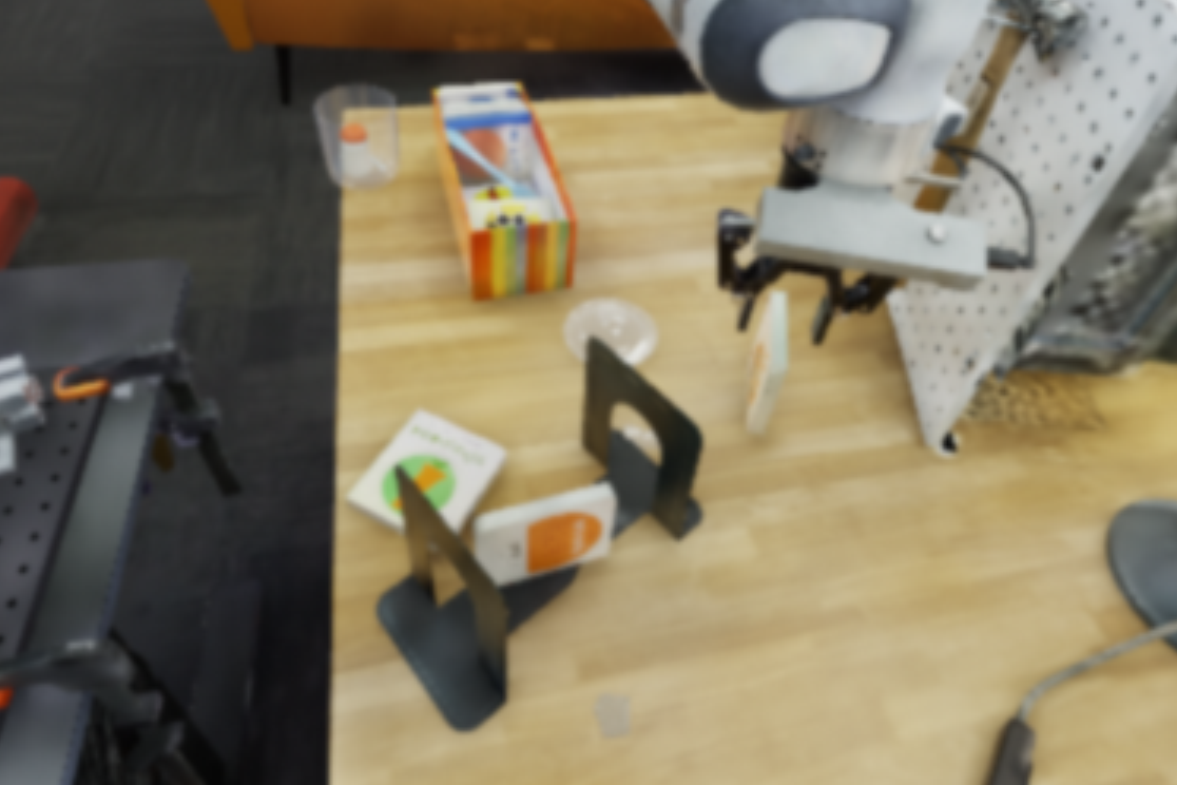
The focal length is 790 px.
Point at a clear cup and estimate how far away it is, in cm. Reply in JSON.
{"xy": [371, 106], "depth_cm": 94.2}
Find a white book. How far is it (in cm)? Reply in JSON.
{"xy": [529, 536], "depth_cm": 55.7}
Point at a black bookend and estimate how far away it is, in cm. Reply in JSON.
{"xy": [428, 634], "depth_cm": 56.7}
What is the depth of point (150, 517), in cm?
140.0
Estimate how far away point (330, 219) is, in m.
2.016
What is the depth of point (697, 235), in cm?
92.1
